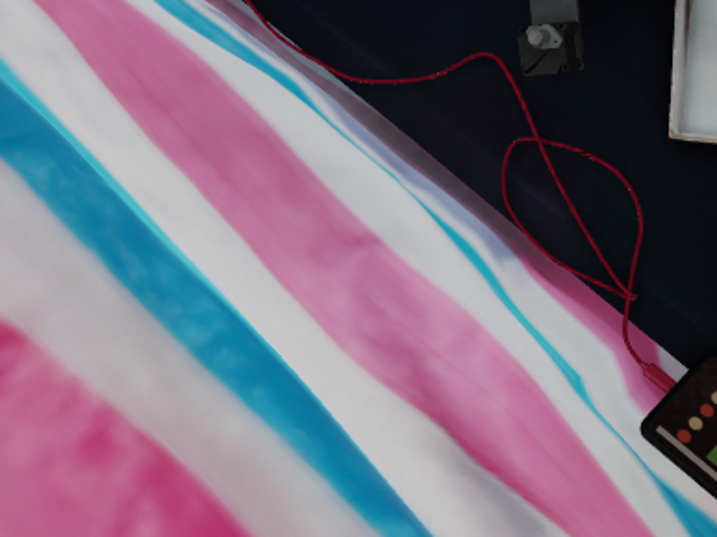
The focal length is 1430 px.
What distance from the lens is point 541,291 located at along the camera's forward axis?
39.11 inches

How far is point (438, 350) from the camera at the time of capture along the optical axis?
31.66 inches

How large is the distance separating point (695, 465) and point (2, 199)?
478mm

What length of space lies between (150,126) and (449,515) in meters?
0.28

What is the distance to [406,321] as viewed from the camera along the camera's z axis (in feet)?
2.67

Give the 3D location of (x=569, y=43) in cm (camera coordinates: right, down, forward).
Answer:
(10.5, -11.3, 72.5)

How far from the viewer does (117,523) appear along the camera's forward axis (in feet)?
1.97

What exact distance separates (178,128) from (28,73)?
0.314 feet

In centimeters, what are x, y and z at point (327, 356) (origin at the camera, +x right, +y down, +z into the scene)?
(-1.7, 4.8, 78.9)

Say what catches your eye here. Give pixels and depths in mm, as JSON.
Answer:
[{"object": "red charging cable", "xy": [630, 282], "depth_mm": 969}]

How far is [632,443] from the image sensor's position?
3.132ft

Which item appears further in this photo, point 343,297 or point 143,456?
point 343,297

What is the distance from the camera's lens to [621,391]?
98.5 cm

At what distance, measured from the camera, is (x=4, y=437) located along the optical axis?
0.61 metres

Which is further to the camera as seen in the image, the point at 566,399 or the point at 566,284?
the point at 566,284

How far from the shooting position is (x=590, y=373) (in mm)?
951

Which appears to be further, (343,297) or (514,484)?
(343,297)

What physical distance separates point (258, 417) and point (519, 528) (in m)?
0.16
